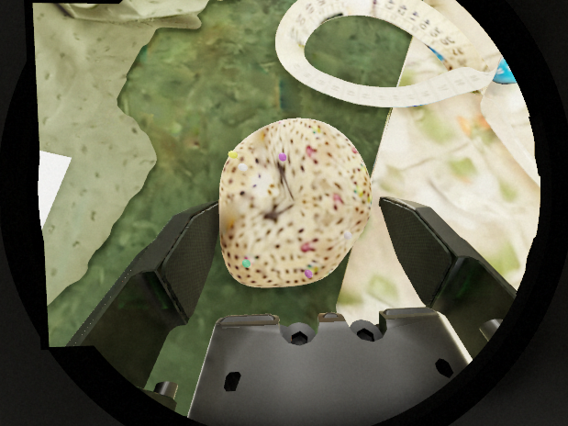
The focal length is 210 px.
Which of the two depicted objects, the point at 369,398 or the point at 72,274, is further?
the point at 72,274

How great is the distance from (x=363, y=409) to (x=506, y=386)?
18mm

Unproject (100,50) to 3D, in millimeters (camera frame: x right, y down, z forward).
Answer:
(-115, -107, 140)

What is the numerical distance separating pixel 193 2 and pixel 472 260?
0.702ft

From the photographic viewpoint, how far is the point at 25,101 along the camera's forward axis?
1.2cm

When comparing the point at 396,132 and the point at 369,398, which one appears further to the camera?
the point at 396,132

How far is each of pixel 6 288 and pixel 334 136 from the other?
0.341ft

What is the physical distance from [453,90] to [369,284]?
127 millimetres

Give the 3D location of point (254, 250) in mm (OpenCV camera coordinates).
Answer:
(-11, 15, 98)

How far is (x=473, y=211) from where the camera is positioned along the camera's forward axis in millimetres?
114

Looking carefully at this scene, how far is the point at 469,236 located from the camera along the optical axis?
0.372 feet

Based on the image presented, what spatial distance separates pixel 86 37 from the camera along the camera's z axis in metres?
0.142

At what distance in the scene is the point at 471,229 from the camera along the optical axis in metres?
0.114

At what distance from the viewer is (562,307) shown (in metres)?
0.010

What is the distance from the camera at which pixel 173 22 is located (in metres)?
0.138

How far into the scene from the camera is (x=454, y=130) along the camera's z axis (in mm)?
118

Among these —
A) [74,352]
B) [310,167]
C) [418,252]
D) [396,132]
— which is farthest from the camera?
[396,132]
